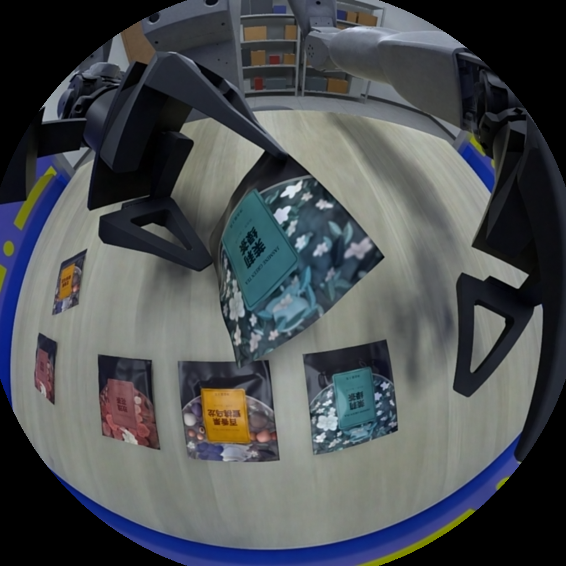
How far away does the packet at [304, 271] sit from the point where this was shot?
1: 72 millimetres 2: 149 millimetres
1
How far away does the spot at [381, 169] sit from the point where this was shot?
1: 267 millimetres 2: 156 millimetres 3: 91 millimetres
1
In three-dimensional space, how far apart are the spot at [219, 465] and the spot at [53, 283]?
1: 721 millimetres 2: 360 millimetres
2
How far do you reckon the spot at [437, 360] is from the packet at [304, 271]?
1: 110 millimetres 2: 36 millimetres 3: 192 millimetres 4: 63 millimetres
3
